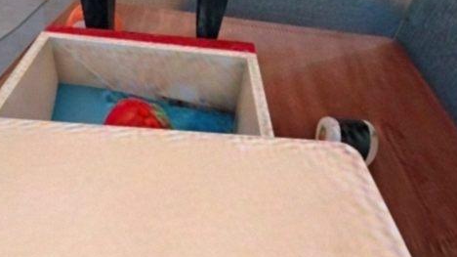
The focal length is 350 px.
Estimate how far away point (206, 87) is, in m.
0.205
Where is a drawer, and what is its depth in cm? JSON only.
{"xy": [171, 80], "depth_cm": 20.3}
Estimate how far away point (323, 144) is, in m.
0.115
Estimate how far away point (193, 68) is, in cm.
19.7
